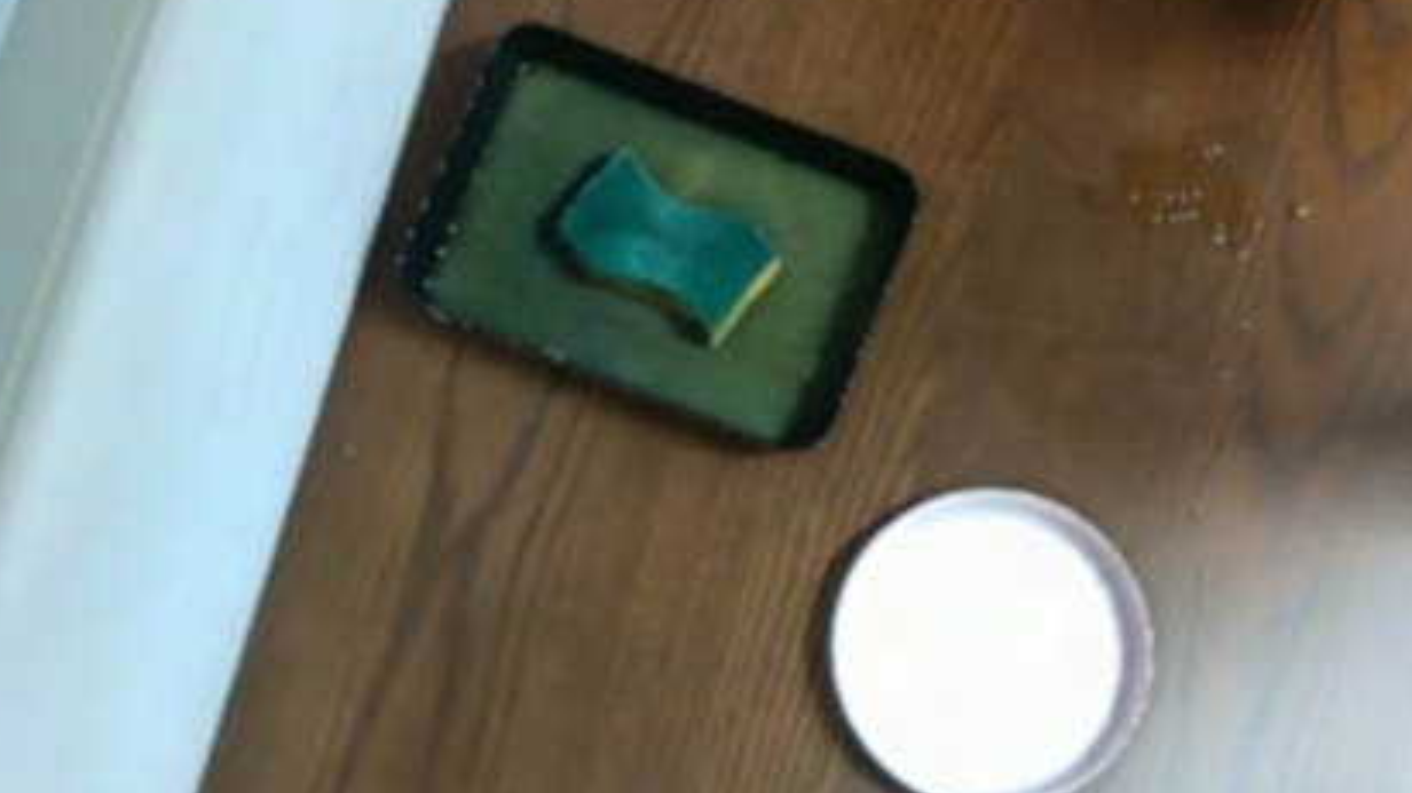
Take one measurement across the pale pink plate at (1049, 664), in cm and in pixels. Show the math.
Actual span ≈ 18.4 cm
Opposite edges: (835, 650), (1150, 650)
Apparent span = 1150 - 835 = 315 px
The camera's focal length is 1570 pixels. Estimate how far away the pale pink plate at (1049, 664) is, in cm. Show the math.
Distance from the camera = focal length · actual span / apparent span = 1570 · 18.4 / 315 = 91.7 cm
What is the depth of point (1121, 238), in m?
0.96
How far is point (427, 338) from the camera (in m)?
0.94
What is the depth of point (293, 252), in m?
0.81
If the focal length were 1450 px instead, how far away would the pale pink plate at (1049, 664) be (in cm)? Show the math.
Distance from the camera = focal length · actual span / apparent span = 1450 · 18.4 / 315 = 84.7 cm
